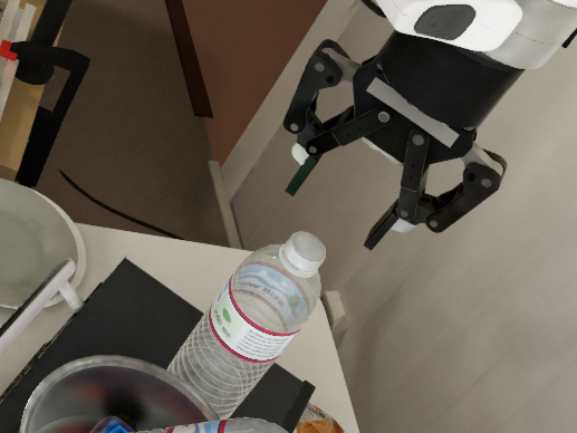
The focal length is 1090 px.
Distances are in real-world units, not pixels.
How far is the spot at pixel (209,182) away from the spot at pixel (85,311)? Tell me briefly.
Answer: Around 5.5 feet.
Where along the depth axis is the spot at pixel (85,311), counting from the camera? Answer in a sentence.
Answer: It's roughly 2.9 feet from the lens.
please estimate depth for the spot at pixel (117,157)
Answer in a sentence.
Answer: I'd estimate 8.0 feet.
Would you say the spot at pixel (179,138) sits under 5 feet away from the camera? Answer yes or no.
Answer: No
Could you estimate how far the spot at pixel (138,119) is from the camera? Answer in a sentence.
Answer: It's 8.4 feet away.
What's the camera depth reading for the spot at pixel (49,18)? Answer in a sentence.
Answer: Its depth is about 4.4 feet.
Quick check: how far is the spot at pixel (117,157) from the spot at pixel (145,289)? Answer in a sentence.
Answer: I'd say 5.1 feet.
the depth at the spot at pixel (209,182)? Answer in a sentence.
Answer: The depth is 8.3 feet.
